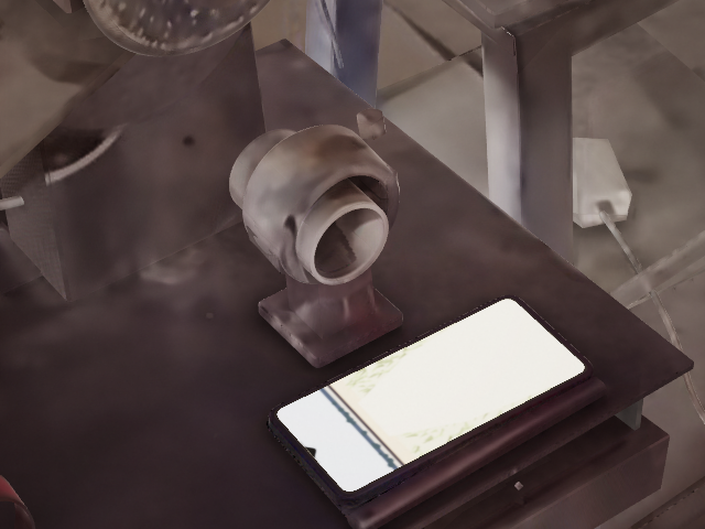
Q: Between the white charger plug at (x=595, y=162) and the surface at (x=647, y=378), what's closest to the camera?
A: the surface at (x=647, y=378)
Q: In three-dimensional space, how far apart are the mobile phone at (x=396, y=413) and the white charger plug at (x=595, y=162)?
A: approximately 655 mm
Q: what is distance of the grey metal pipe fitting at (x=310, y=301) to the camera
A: approximately 1019 mm
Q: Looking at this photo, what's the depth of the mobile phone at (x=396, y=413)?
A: approximately 986 mm
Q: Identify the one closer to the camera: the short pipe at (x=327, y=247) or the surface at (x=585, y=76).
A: the short pipe at (x=327, y=247)
